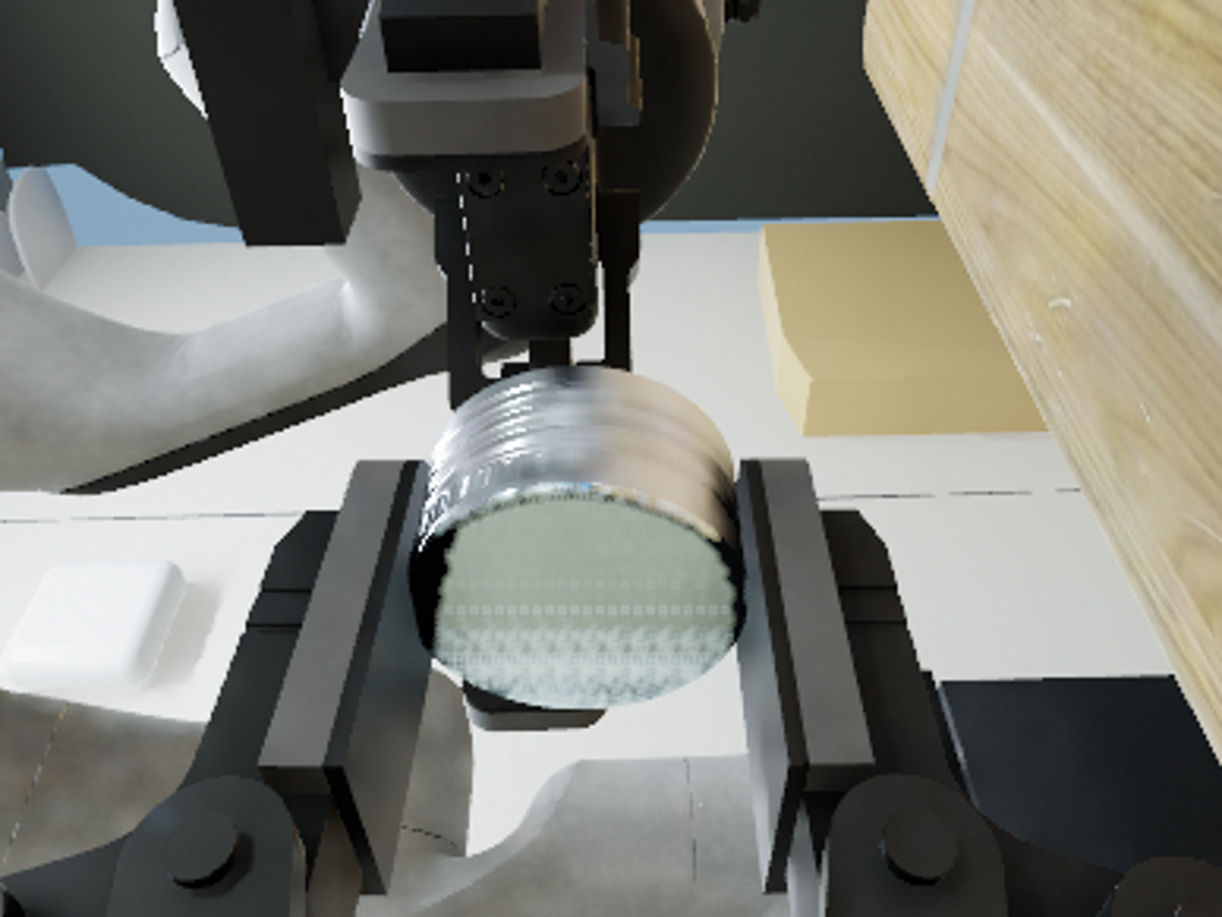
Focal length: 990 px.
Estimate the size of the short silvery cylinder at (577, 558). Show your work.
Actual size ~ 3.9 cm
Endpoints: (577, 365), (577, 709)
Size in the image = 709 - 365 = 344 px
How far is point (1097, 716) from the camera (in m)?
0.600
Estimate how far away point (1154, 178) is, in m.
0.359
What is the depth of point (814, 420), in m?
1.636
